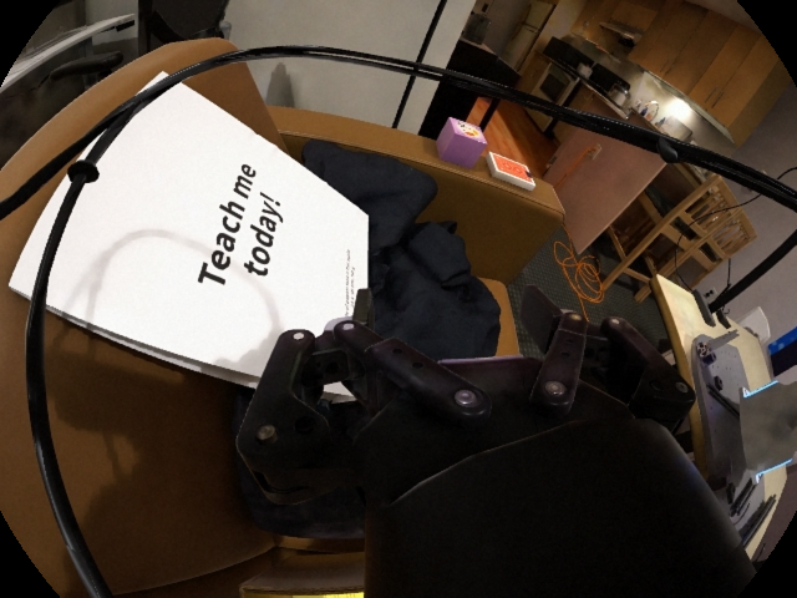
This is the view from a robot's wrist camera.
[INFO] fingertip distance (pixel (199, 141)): 23.6 centimetres.
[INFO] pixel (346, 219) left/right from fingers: 8.1 centimetres left.
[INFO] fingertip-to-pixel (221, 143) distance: 23.4 centimetres.
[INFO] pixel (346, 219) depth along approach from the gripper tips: 19.8 centimetres.
